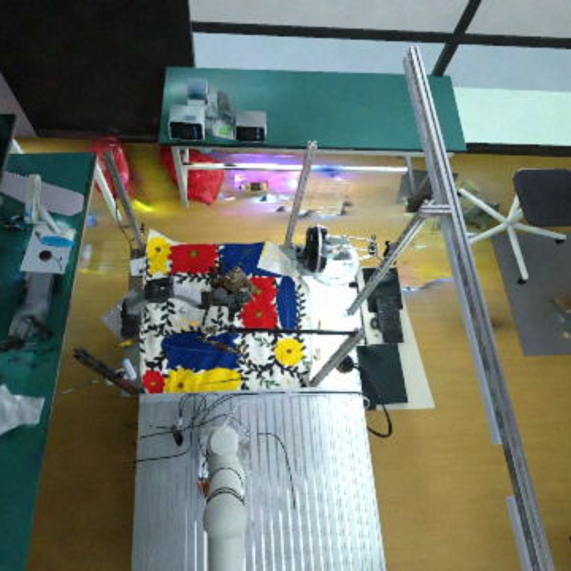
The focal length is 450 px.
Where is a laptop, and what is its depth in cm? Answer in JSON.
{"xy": [387, 364], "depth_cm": 223.8}
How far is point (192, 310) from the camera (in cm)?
233.1
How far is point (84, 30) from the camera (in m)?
2.763
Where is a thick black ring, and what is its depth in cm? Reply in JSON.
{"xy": [318, 241], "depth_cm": 221.5}
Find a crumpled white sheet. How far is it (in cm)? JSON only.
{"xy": [10, 408], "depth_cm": 211.5}
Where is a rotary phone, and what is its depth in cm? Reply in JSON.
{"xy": [233, 283], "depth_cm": 225.1}
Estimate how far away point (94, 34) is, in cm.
278.1
